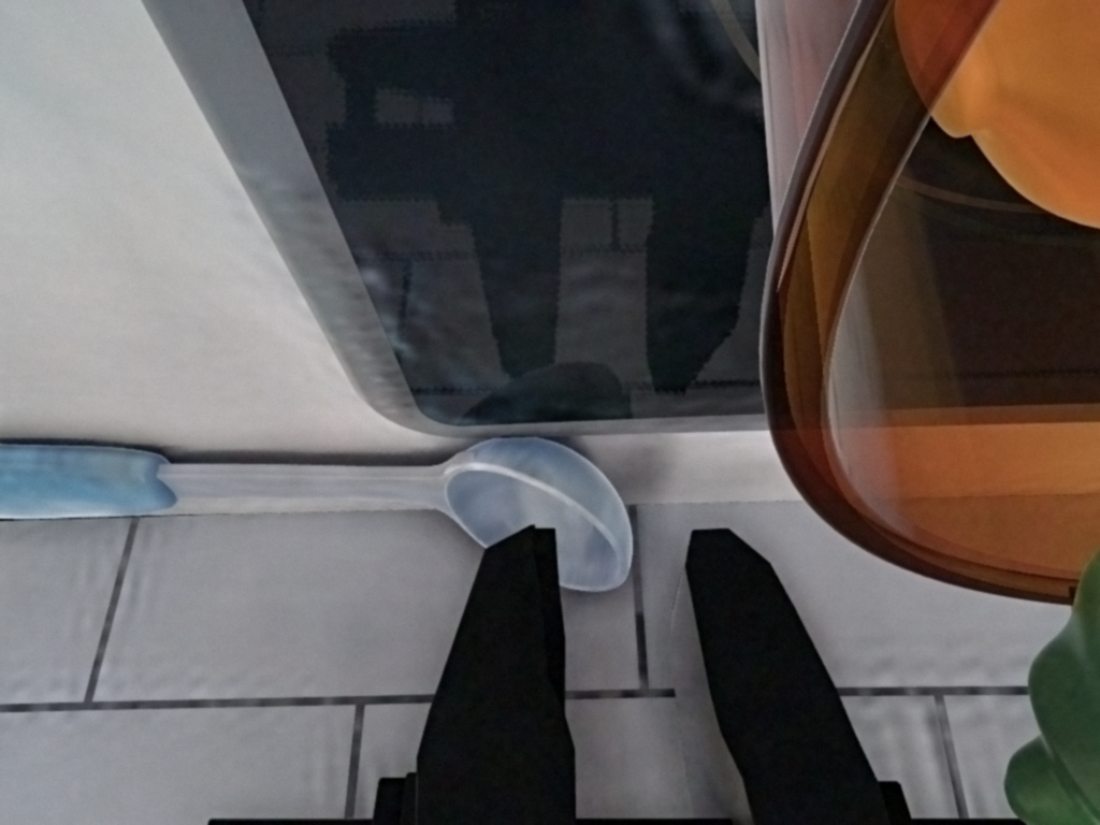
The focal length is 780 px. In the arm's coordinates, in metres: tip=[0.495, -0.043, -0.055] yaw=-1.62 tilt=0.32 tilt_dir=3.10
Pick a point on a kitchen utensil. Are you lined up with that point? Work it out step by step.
Kitchen utensil: pixel (131, 483)
Going straight down, the gripper lands at: (611, 508)
Offset right in the image ≈ -0.077 m
Offset up in the image ≈ 0.004 m
Image right, in the arm's axes = (cos(yaw), sin(yaw)) = (cos(-1.62), sin(-1.62)) = (-0.049, -0.999)
Image up, in the arm's axes = (-sin(yaw), cos(yaw)) = (0.999, -0.049)
Move = offset right × image right + offset up × image up = -0.077 × (-0.049, -0.999) + 0.004 × (0.999, -0.049) = (0.008, 0.077) m
New position = tip + move = (0.495, -0.043) + (0.008, 0.077) = (0.503, 0.034) m
Distance to move = √(0.008² + 0.077²) = 0.077 m
Lined up (within 0.02 m)? 0.077 ≥ 0.02, so no
